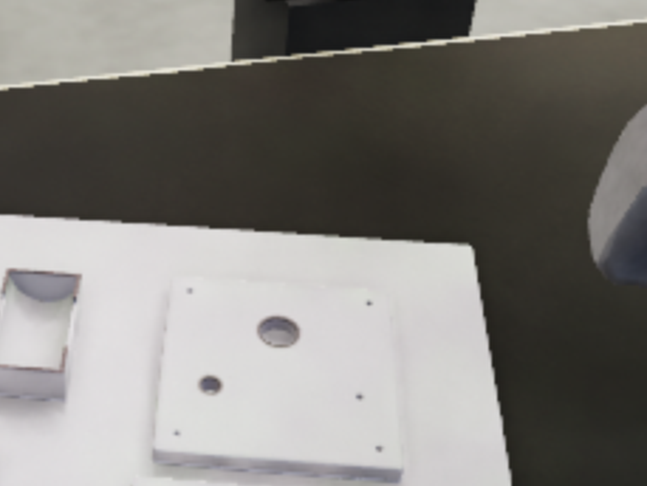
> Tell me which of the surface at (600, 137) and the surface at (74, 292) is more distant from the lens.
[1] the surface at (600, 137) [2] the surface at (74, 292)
1
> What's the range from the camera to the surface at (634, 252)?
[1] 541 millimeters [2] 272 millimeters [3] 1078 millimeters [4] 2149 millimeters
1
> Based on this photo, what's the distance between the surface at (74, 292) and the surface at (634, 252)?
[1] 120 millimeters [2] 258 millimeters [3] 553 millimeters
2
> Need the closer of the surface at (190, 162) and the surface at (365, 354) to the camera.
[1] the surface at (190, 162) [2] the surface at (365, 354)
2
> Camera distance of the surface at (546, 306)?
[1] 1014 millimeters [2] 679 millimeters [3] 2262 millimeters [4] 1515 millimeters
2
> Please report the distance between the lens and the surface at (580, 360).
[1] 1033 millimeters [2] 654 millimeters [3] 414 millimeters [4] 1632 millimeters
2
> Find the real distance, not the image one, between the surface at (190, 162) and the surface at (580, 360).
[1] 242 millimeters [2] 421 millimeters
1
